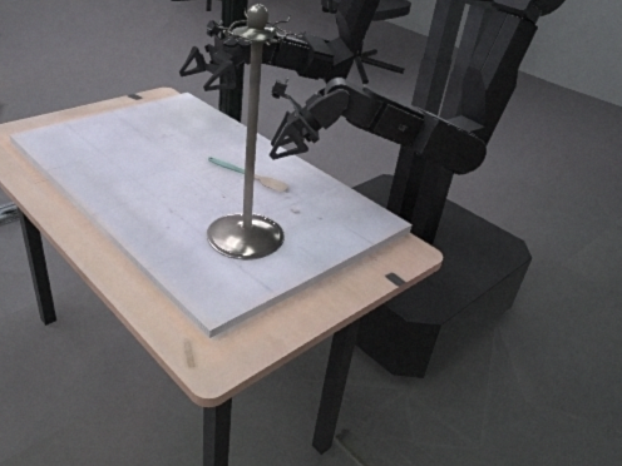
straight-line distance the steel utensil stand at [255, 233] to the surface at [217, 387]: 0.341 metres
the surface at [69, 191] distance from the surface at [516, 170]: 2.208 metres
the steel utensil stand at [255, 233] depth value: 1.109 metres
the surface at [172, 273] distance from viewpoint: 1.022 metres
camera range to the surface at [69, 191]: 1.189 metres
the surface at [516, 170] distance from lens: 2.819 metres
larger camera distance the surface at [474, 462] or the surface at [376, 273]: The surface at [474, 462]
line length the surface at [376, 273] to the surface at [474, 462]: 0.686 metres
